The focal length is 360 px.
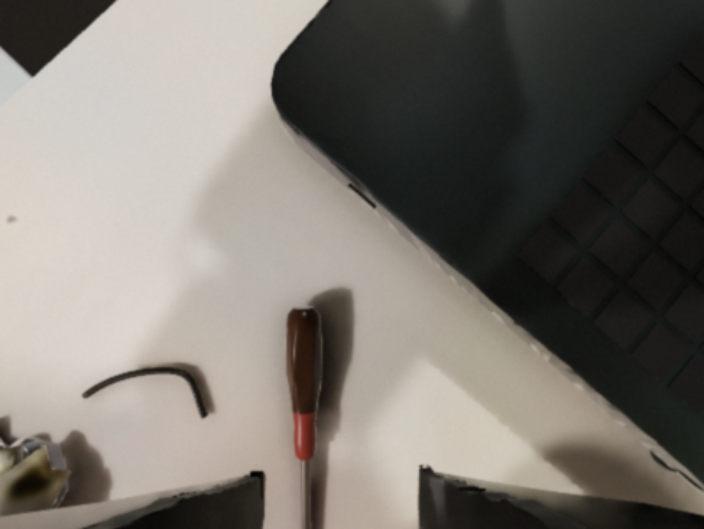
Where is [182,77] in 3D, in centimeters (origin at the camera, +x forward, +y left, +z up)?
(15.9, 7.4, 8.2)

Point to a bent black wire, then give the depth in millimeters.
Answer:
(172, 370), 151 millimeters

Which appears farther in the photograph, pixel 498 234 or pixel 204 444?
pixel 204 444

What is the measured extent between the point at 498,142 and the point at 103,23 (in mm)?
174

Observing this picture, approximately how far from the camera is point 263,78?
0.529 feet

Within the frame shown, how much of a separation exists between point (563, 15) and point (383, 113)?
0.073 metres

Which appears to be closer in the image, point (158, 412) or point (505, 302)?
point (505, 302)

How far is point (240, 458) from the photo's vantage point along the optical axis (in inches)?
6.07

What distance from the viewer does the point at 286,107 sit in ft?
0.410

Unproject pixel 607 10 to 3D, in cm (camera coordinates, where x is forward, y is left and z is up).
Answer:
(12.9, -9.1, 9.0)

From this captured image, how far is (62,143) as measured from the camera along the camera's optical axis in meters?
0.155

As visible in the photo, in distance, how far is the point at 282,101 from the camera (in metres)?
0.125

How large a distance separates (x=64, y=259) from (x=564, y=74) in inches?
8.23

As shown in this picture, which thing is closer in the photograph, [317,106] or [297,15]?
[317,106]

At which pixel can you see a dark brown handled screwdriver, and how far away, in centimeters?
(310, 346), 14.4 centimeters

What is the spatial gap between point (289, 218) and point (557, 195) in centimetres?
10.5

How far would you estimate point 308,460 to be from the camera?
0.150 meters

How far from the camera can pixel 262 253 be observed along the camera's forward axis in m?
0.159

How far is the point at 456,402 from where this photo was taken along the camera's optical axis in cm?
16.1
